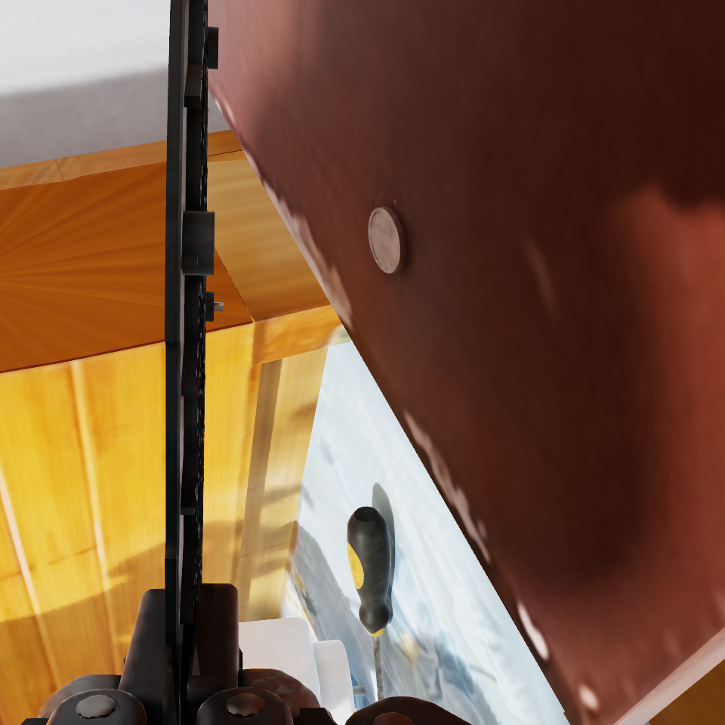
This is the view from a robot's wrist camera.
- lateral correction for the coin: right
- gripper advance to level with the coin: 12.5 cm
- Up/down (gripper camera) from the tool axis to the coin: up
